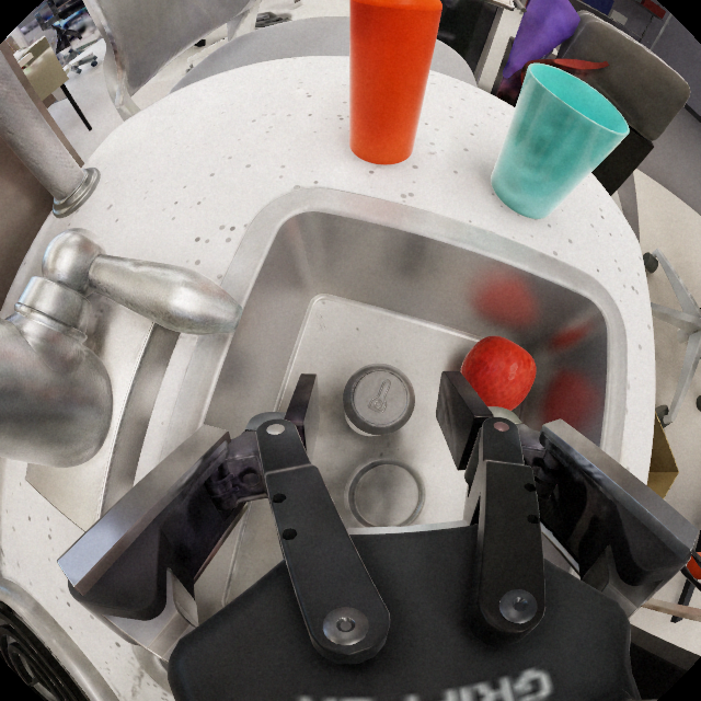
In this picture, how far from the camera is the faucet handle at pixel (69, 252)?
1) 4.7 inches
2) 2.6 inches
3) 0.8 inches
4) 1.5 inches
2) 2.6 inches
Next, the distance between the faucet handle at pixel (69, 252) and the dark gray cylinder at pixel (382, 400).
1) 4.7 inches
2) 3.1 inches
1) 4.7 inches
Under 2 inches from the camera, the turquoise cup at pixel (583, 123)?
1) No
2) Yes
1) No
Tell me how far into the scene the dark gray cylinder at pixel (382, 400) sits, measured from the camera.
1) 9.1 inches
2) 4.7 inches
2) 4.7 inches
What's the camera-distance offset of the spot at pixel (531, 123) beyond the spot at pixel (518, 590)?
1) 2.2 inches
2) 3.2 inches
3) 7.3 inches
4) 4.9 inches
1) 2.2 inches
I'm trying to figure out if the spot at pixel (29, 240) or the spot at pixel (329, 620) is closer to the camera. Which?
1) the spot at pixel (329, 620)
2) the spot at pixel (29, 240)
1) the spot at pixel (329, 620)
